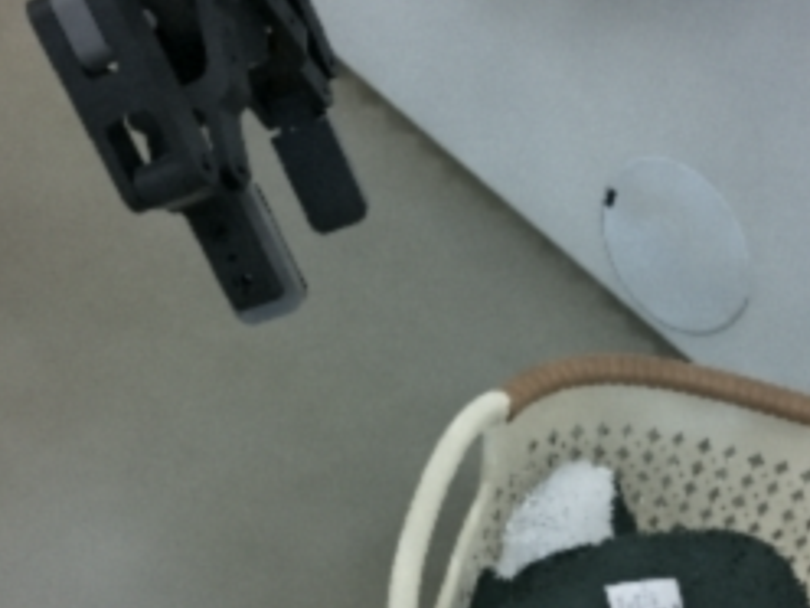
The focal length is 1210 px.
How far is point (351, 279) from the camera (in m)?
0.70
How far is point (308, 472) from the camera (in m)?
0.61
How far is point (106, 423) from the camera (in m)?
0.62
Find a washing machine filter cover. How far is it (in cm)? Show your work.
Pixel: (664, 207)
Edge pixels: (633, 160), (718, 329)
Size in pixels = √((718 − 633)² + (329 − 160)²) = 189 px
Real size ≈ 9.9 cm
Distance = focal length × real size ÷ size in pixels = 1210 × 9.9 ÷ 189 = 63.4 cm
